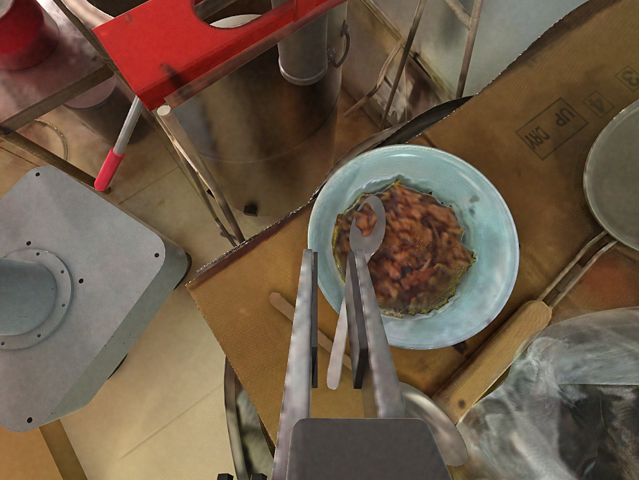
Query: which is deeper the mesh sieve @ (619, 181) or the spoon @ (369, 248)
Reply in plain English.
Result: It's the mesh sieve.
Query: Identify the one closer to the camera: the spot at (247, 223) or the red noodle press @ (150, 33). Reply in plain English.
Result: The red noodle press @ (150, 33), I think.
Query: Guess how far the spot at (492, 296) is from the lens. In mm, please. Reply in plain English.
Result: 250 millimetres or so.
